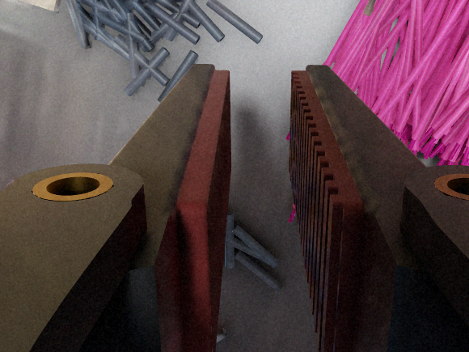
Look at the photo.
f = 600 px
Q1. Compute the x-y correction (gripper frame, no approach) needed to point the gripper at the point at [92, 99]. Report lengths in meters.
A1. Move the gripper 0.056 m left and 0.015 m down.

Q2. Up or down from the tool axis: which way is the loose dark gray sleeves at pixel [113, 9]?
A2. Shift up.

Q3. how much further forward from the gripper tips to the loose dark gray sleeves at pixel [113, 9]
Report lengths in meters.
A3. 0.086 m in the pointing direction.

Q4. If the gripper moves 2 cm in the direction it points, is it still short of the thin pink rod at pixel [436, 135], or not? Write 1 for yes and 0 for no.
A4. 1

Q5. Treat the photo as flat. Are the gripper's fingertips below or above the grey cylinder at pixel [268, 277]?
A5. The gripper's fingertips appear above the grey cylinder at pixel [268, 277] in the photo.

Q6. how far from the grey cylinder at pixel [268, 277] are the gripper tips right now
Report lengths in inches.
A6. Estimated at 4.0 in.

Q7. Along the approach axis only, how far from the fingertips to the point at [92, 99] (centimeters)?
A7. Around 8.7 cm forward.

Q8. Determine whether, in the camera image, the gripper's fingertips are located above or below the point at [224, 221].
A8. In the camera image, the gripper's fingertips are above the point at [224, 221].

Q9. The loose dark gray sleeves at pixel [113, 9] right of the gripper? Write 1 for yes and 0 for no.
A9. 0

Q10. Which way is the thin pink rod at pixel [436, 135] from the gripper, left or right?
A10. Confirmed: right.

